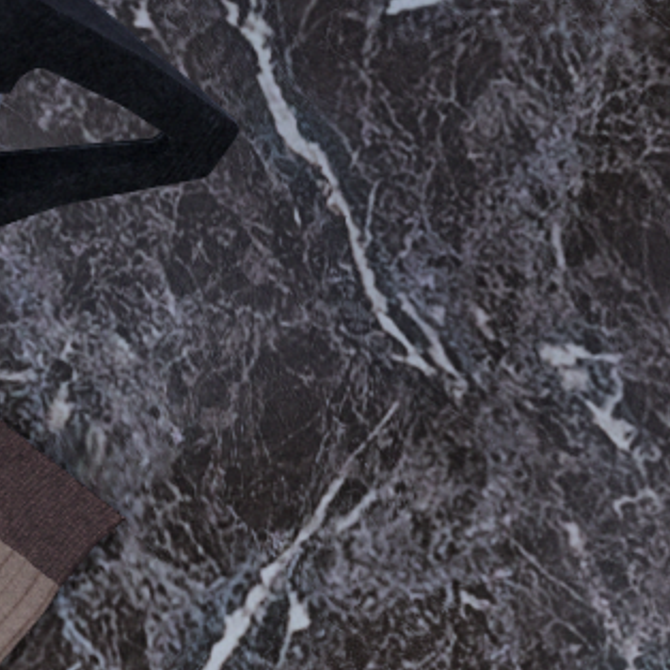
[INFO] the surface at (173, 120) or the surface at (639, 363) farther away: surface at (639, 363)
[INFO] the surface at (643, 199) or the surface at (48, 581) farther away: surface at (643, 199)
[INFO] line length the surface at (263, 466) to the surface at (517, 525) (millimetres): 84
